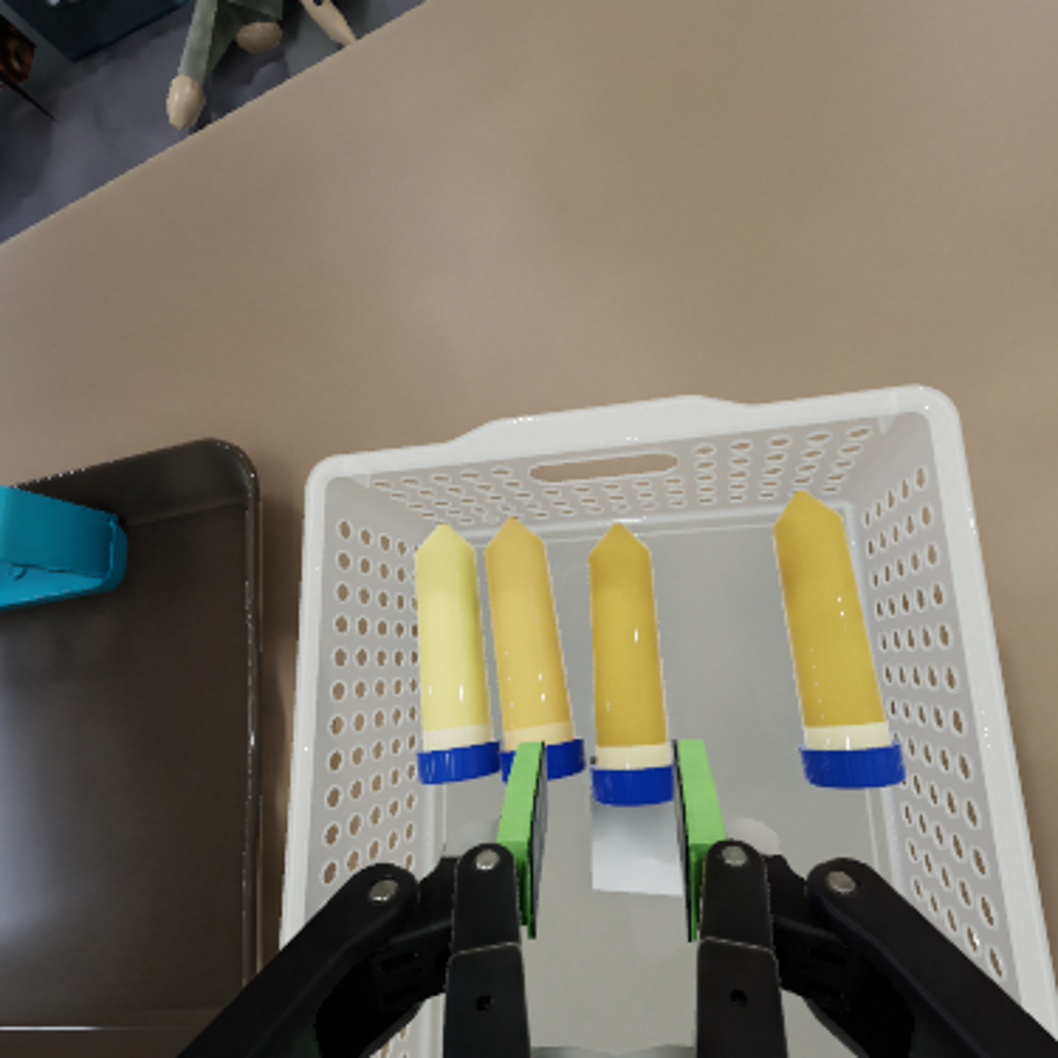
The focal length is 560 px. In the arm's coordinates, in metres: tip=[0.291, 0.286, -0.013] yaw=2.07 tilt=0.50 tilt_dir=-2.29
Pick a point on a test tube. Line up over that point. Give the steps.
Test tube: at (616, 591)
Going straight down, the gripper lands at: (634, 748)
Gap right in the image ≈ -0.006 m
Gap up in the image ≈ 0.058 m
Image right, in the arm's axes = (cos(yaw), sin(yaw)) = (cos(2.07), sin(2.07)) = (-0.479, 0.878)
Image up, in the arm's axes = (-sin(yaw), cos(yaw)) = (-0.878, -0.479)
Move = gap right × image right + gap up × image up = -0.006 × (-0.479, 0.878) + 0.058 × (-0.878, -0.479) = (-0.048, -0.033) m
Target = tip + move = (0.291, 0.286) + (-0.048, -0.033) = (0.243, 0.253) m
Distance to move = √((-0.048)² + (-0.033)²) = 0.058 m
Already lined up (within 0.02 m)? 0.058 ≥ 0.02, so no
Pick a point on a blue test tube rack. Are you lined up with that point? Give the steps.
Blue test tube rack: at (15, 540)
Going straight down, the gripper lands at: (634, 748)
Gap right in the image ≈ -0.288 m
Gap up in the image ≈ 0.091 m
Image right, in the arm's axes = (cos(yaw), sin(yaw)) = (cos(2.07), sin(2.07)) = (-0.479, 0.878)
Image up, in the arm's axes = (-sin(yaw), cos(yaw)) = (-0.878, -0.479)
Move = gap right × image right + gap up × image up = -0.288 × (-0.479, 0.878) + 0.091 × (-0.878, -0.479) = (0.058, -0.296) m
Target = tip + move = (0.291, 0.286) + (0.058, -0.296) = (0.349, -0.010) m
Distance to move = √(0.058² + (-0.296)²) = 0.302 m
Lined up (within 0.02 m)? 0.302 ≥ 0.02, so no
